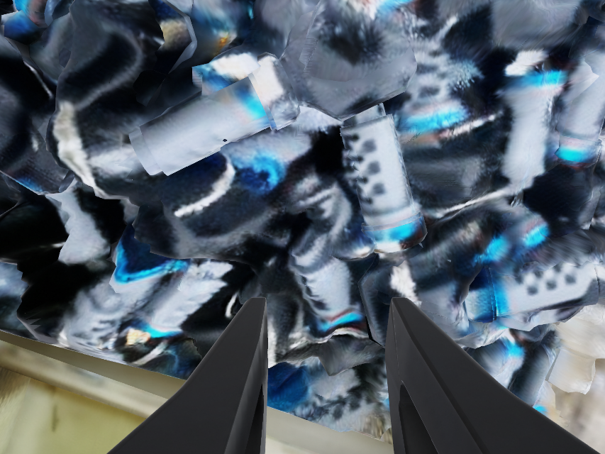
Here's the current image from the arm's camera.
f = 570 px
extra camera distance the surface at (47, 250) compared to the light grey cylinder at (361, 135): 2.5 centimeters
the surface at (577, 357) depth: 19.3 centimeters
distant one of the surface at (407, 214), the surface at (32, 338): The surface at (32, 338)
line length the light grey cylinder at (361, 135) to the surface at (349, 423): 10.2 centimeters
measured distance the surface at (47, 250) to the surface at (206, 154): 6.5 centimeters
